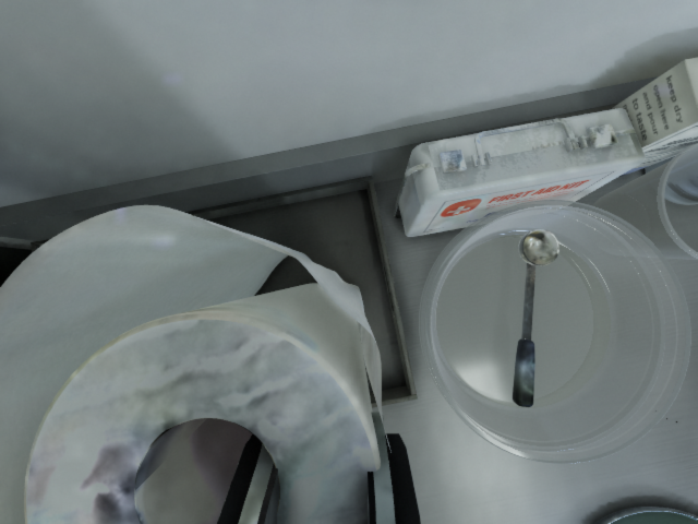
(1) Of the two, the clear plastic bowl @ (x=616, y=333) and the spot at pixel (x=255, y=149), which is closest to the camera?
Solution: The spot at pixel (x=255, y=149).
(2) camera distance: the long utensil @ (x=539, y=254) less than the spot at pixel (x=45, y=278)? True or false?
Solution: False.
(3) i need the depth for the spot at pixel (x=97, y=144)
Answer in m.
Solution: 0.227 m.
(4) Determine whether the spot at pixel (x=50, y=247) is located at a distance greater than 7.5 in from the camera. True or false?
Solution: False.
